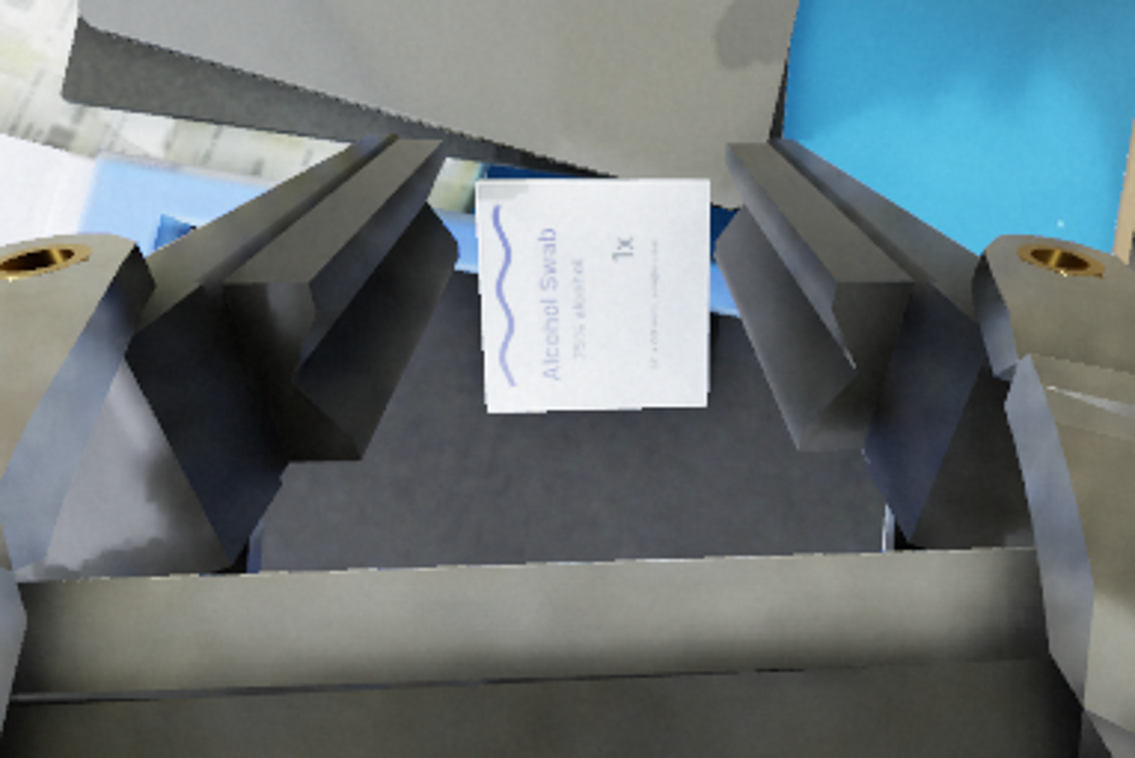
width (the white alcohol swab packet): 5 centimetres.
